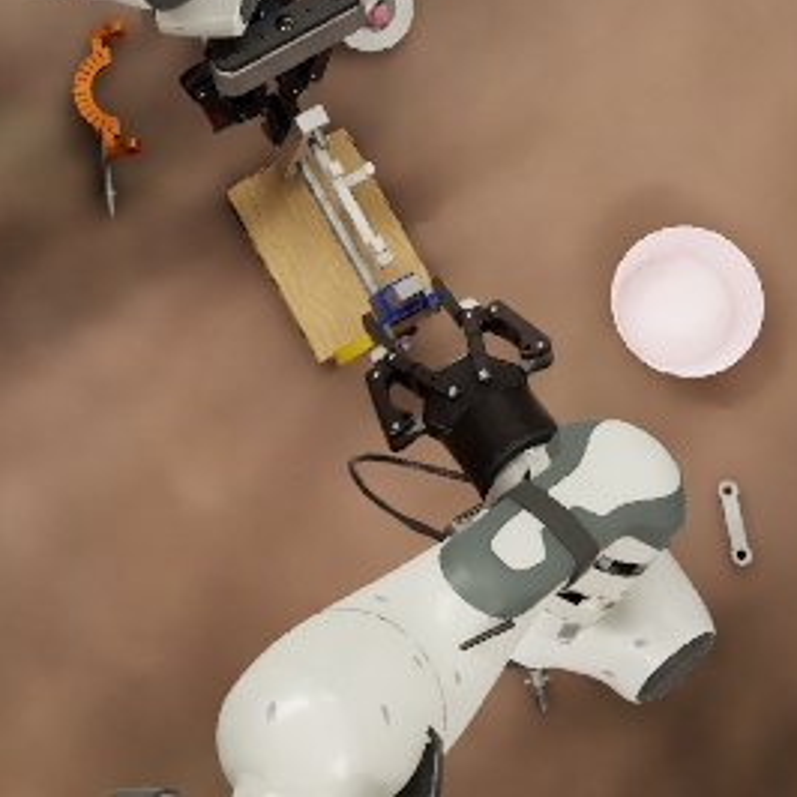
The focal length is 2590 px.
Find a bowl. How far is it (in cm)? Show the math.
Position in the image: (708, 289)
Edge pixels: (611, 302), (763, 302)
Size in pixels = 763 - 611 = 152 px
True size ~ 11.8 cm
Depth = focal length * true size / size in pixels = 2590 * 11.8 / 152 = 201.1 cm
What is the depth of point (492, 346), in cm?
208.7
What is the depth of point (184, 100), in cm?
212.3
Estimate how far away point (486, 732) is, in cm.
202.8
